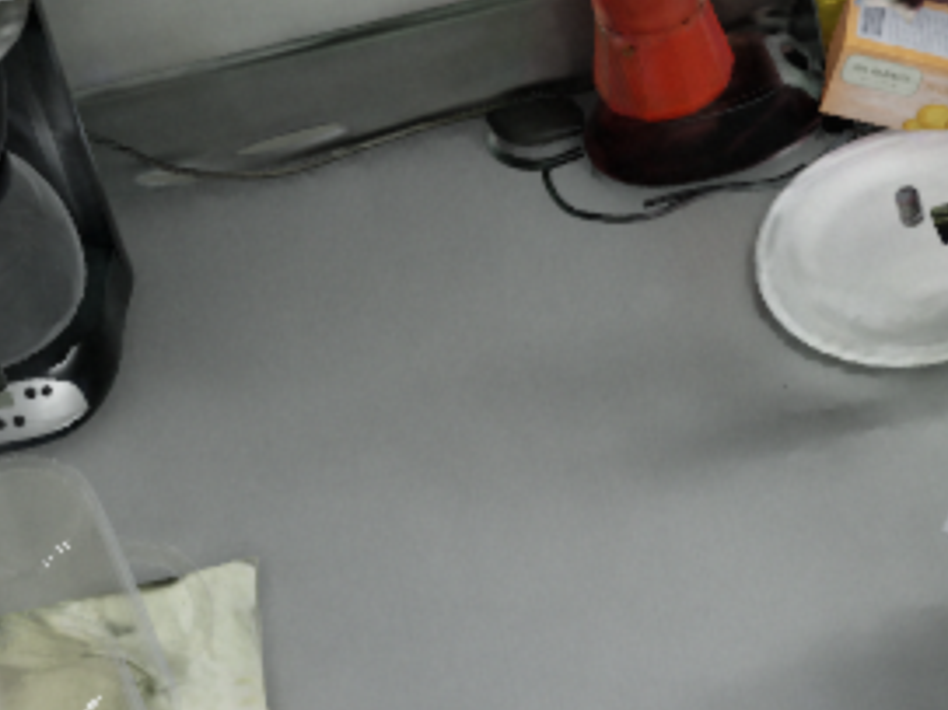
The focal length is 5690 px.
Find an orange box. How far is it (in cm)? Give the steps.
Pixel: (928, 54)
Edges: (906, 131), (936, 4)
Size in pixels = sqrt((936 - 906)^2 + (131 - 4)^2) = 130 px
Actual size: about 9.6 cm
Distance = focal length * actual size / size in pixels = 5690 * 9.6 / 130 = 420.2 cm
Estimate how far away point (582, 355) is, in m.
4.073
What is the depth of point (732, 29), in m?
4.224
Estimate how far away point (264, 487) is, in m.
4.028
